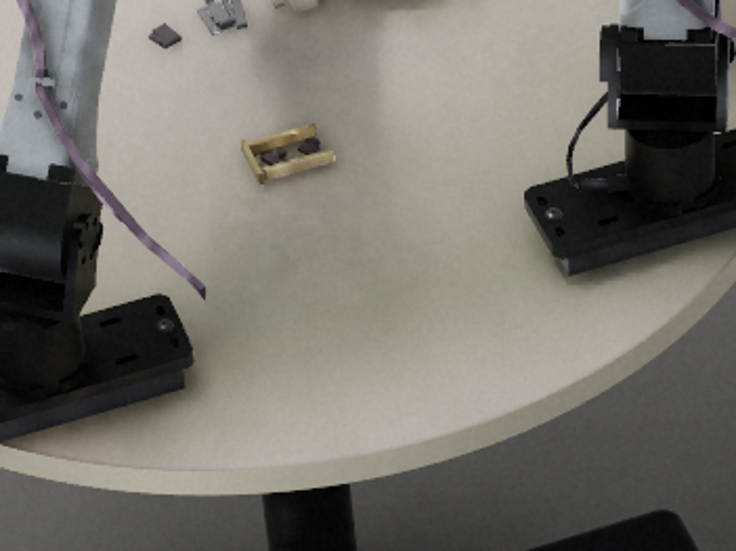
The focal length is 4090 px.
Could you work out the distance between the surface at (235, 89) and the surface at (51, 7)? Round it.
1 ft
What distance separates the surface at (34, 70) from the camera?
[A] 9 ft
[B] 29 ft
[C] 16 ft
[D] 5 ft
A
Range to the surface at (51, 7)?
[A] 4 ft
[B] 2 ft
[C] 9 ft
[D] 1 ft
C
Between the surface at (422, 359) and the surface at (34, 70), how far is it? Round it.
1 ft
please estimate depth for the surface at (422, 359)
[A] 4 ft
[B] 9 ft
B
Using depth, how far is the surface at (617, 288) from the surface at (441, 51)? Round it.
1 ft
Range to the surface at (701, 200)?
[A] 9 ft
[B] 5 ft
A
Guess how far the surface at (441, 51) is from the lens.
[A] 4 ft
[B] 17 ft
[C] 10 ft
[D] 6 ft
C
